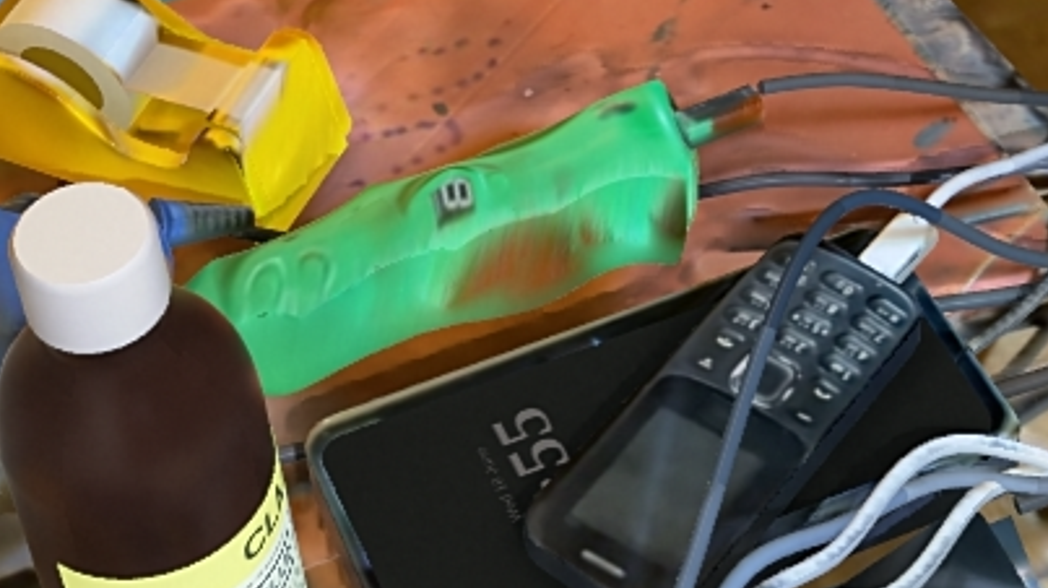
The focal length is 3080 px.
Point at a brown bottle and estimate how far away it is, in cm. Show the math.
Position in the image: (170, 511)
Opposite edges: (36, 574), (288, 506)
Size in pixels = √((288 - 36)² + (574 - 506)²) = 261 px
Actual size ≈ 5.4 cm
Depth = focal length × actual size / size in pixels = 3080 × 5.4 / 261 = 63.7 cm
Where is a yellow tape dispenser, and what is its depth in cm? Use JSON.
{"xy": [92, 35], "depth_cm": 80.7}
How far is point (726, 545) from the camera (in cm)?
72.1
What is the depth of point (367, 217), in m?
0.78
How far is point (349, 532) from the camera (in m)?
0.73
